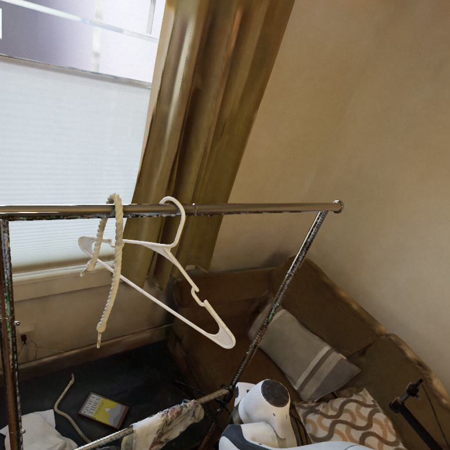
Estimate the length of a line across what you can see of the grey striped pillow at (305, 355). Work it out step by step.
Real size ≈ 28.8 cm
Opposite edges: (287, 378), (320, 338)
Size in the image = √((320 - 287)² + (378 - 338)²) = 52 px
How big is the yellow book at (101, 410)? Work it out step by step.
Real size ≈ 18.4 cm
Opposite edges: (84, 403), (123, 419)
Size in the image = √((123 - 84)² + (419 - 403)²) = 42 px
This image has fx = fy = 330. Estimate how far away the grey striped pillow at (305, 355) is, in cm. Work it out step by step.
Depth = focal length · real size / size in the image = 330 · 28.8 / 52 = 182.8 cm
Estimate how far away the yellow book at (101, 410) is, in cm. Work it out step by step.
Depth = focal length · real size / size in the image = 330 · 18.4 / 42 = 144.6 cm
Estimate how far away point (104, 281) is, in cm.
182.0
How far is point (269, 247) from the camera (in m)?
2.57
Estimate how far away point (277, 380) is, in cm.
182.0
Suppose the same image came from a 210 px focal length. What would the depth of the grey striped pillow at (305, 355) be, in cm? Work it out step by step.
Depth = focal length · real size / size in the image = 210 · 28.8 / 52 = 116.3 cm
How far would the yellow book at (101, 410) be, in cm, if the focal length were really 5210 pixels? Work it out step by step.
Depth = focal length · real size / size in the image = 5210 · 18.4 / 42 = 2282.5 cm
